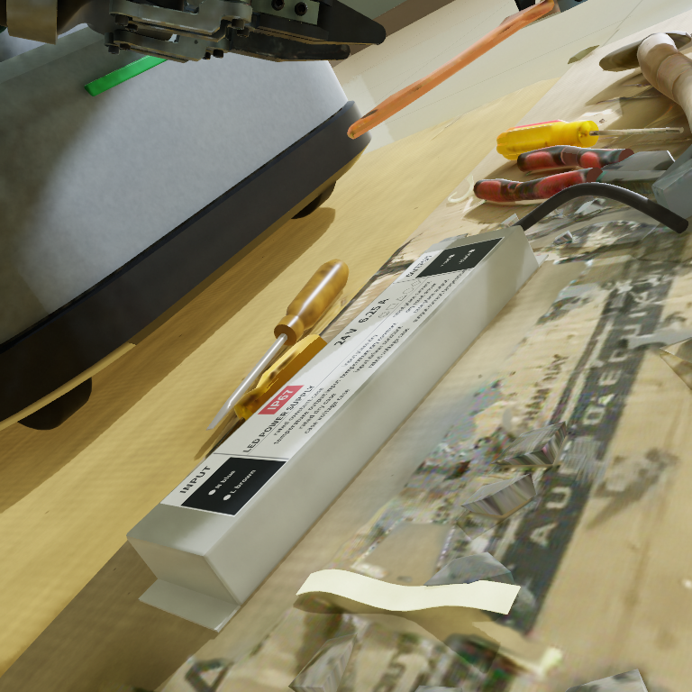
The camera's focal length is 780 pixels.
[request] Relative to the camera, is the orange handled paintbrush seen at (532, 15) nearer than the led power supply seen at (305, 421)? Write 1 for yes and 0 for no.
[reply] 0
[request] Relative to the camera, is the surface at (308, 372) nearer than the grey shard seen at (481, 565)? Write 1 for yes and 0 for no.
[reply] 0
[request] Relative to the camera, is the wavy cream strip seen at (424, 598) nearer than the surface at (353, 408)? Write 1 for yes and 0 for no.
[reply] 1
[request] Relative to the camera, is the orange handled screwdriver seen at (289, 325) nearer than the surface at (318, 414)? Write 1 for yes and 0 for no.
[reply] 0
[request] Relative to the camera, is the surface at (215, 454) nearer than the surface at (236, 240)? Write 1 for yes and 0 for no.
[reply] 1
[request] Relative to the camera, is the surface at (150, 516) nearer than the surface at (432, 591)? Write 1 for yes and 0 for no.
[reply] 0
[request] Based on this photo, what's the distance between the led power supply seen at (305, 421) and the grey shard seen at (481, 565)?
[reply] About 11.9 cm.
